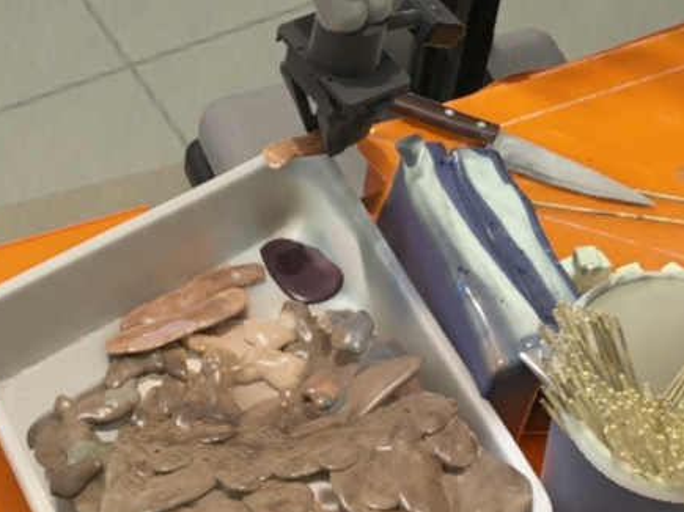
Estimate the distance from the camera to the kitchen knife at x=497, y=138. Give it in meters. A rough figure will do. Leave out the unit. 2.2
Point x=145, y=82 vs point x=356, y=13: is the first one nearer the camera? no
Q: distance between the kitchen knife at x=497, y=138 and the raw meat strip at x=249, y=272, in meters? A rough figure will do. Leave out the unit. 0.3
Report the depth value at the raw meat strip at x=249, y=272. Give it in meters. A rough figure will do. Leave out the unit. 2.1
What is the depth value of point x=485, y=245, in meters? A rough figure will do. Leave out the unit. 2.0
